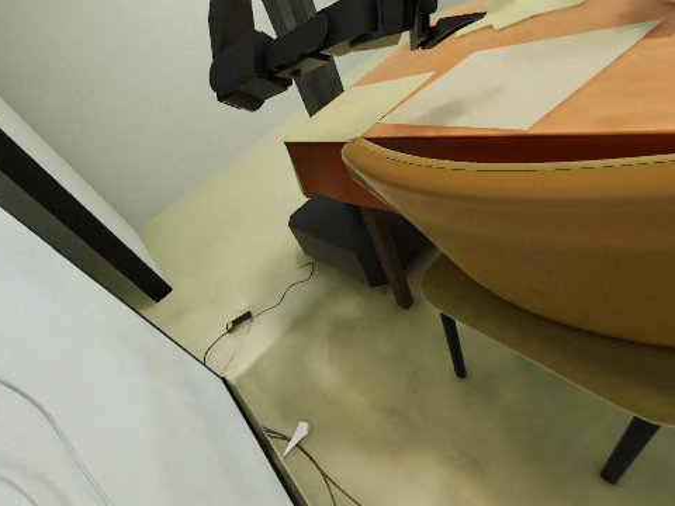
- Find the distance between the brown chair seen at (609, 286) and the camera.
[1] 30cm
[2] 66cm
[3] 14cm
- [1] 30cm
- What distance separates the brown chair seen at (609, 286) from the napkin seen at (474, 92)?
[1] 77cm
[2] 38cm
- [2] 38cm
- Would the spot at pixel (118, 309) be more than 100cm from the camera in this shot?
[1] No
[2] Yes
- [1] No
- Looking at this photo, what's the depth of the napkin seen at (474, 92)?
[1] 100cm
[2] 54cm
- [2] 54cm
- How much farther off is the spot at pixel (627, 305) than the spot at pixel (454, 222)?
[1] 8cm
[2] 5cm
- [2] 5cm
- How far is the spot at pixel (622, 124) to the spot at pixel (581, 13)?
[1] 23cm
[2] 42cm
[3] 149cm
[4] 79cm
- [2] 42cm
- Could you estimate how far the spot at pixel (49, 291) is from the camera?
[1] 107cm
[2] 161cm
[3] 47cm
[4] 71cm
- [3] 47cm
